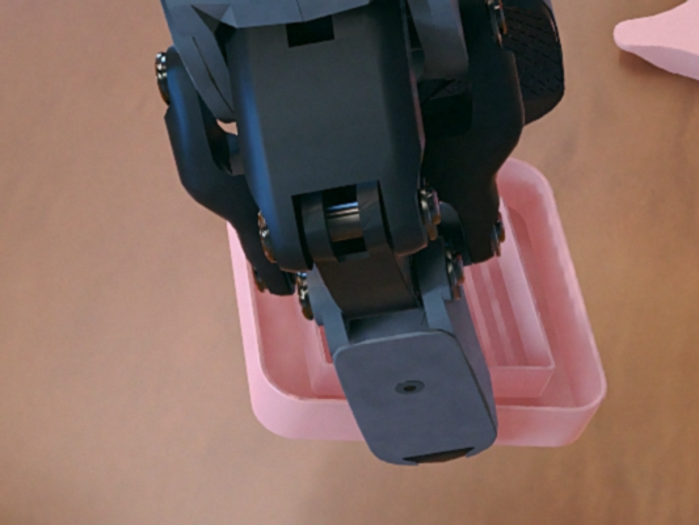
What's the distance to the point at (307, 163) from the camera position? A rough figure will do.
The depth of the point at (307, 163) is 0.27 m.

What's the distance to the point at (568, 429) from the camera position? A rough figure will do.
The depth of the point at (568, 429) is 0.35 m.

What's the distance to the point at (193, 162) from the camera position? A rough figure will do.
The depth of the point at (193, 162) is 0.29 m.

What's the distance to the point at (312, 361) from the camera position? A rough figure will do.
The depth of the point at (312, 361) is 0.35 m.

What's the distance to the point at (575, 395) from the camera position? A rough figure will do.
The depth of the point at (575, 395) is 0.36 m.

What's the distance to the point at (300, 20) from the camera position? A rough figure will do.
The depth of the point at (300, 20) is 0.26 m.

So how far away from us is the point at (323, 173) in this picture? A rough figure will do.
Looking through the camera, the point at (323, 173) is about 0.27 m away.

